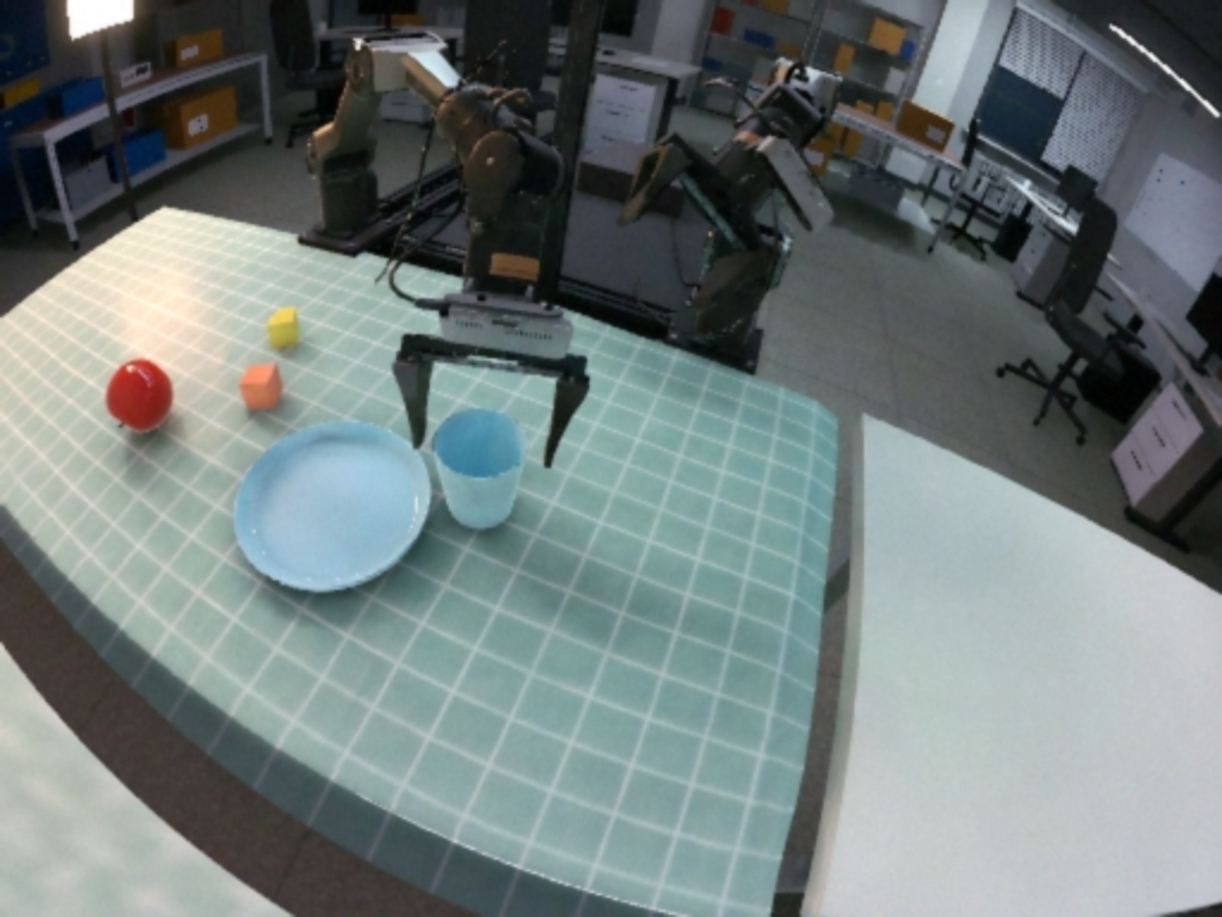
The estimated length of the blue cup near (471, 445) is 3.9 in.
As for the blue plate near (292, 531) and the orange cube near (266, 392), the farther away is the orange cube.
To grasp the blue cup near (471, 445), the gripper must open about 2.6 in.
